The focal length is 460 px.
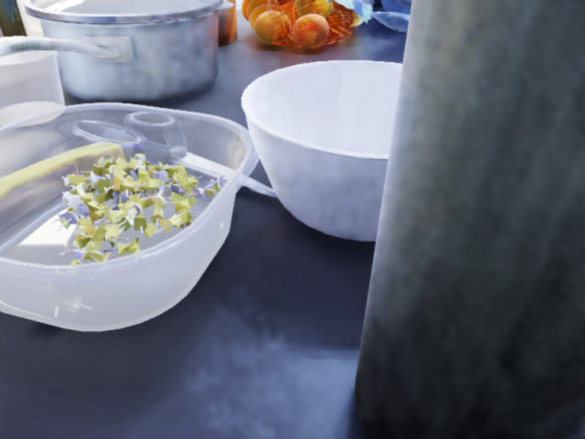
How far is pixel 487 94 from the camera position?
0.308 feet

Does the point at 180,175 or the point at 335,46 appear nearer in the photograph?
the point at 180,175

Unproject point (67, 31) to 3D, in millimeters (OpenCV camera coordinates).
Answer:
(-212, -177, 437)

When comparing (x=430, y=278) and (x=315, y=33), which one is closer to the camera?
(x=430, y=278)

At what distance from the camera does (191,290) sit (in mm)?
259

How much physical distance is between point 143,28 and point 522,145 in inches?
16.60

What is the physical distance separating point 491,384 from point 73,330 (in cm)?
19.6

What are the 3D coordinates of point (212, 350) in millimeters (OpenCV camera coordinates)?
(-39, 64, 225)

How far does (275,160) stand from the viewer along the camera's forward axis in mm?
258

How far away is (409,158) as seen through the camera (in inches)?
4.76

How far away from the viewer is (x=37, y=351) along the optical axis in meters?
0.22

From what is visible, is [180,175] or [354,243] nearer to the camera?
[354,243]

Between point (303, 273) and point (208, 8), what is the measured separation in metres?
0.32

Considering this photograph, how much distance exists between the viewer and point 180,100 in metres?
0.50

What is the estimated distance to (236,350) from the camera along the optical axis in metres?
0.23

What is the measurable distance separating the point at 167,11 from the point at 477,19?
40.6cm

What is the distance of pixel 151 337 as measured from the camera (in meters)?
0.23
